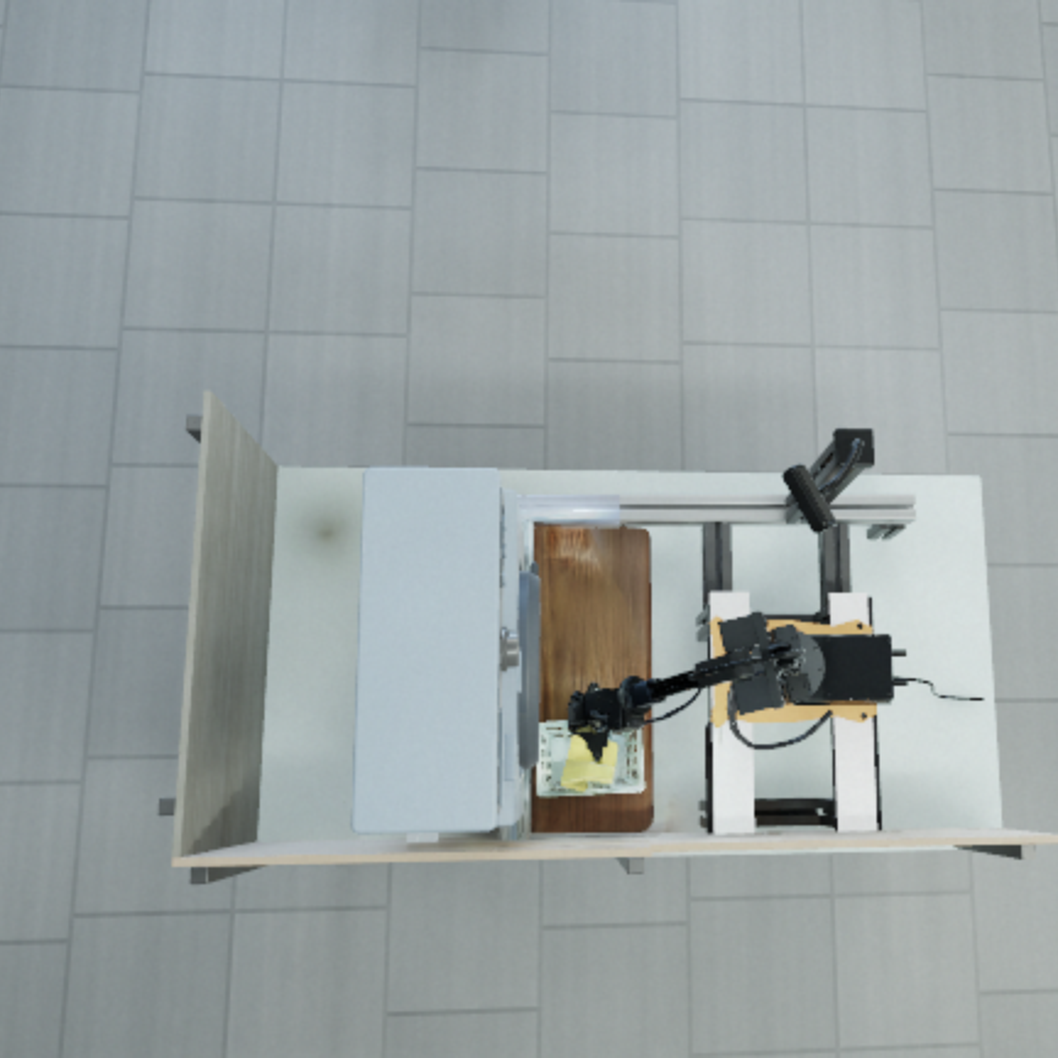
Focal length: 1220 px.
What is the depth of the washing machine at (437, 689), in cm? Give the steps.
True size ≈ 37.5 cm
Opposite edges: (437, 468), (437, 832)
Size in the image = 832 - 468 = 364 px
Depth = focal length × true size / size in the image = 1220 × 37.5 / 364 = 125.7 cm
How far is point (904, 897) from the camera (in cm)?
258.4
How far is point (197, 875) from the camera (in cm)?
137.3
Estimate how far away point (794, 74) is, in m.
2.946
